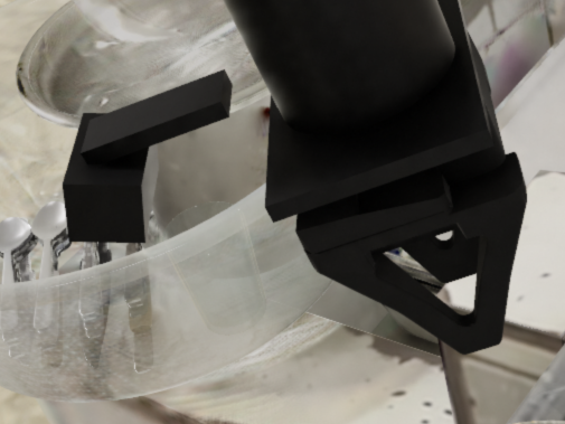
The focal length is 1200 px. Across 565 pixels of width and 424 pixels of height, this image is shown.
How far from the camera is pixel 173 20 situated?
3.202 ft

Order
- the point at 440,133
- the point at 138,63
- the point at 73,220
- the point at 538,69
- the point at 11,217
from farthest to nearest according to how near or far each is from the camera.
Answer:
the point at 538,69 → the point at 11,217 → the point at 138,63 → the point at 73,220 → the point at 440,133

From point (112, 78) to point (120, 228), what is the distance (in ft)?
1.859

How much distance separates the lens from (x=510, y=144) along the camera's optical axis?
122.1 centimetres

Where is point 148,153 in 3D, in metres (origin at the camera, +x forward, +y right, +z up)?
(0.383, -0.043, 0.019)

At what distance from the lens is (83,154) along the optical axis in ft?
1.227

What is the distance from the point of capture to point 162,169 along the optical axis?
3.020 feet

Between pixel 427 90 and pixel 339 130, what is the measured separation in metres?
0.028

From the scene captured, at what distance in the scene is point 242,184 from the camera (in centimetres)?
91.8

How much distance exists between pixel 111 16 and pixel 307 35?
0.699 metres

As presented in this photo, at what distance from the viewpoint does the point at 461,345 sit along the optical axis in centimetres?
39.9

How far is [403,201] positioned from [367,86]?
0.118 ft

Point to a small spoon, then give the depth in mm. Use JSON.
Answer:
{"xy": [50, 214], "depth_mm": 1075}

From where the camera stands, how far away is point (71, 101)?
916 mm

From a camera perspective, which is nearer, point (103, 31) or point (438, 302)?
point (438, 302)

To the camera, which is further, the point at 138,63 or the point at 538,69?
the point at 538,69

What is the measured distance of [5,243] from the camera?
1.062 meters

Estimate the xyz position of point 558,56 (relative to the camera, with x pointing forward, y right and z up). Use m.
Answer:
(1.315, 0.305, 0.172)
